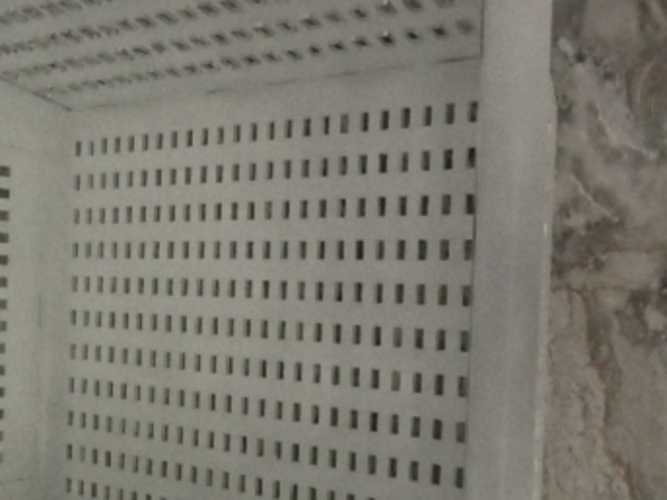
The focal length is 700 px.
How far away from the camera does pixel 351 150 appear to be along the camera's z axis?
287 mm

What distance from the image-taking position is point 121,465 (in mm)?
366

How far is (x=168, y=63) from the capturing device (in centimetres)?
32.0

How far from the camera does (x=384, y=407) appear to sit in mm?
265

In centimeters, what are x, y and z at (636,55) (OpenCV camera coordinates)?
(9.8, -6.4, 21.5)

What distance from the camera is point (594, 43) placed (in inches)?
8.91

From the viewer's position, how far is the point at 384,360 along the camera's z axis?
26.7cm

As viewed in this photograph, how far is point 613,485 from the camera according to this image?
205 mm

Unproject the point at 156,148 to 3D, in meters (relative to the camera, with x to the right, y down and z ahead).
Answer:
(-0.068, -0.042, 0.363)

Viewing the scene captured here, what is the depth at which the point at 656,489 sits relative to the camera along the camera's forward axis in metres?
0.20

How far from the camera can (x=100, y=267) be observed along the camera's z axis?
38.4 centimetres

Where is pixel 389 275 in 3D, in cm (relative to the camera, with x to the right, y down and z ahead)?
(2.5, 1.0, 26.9)
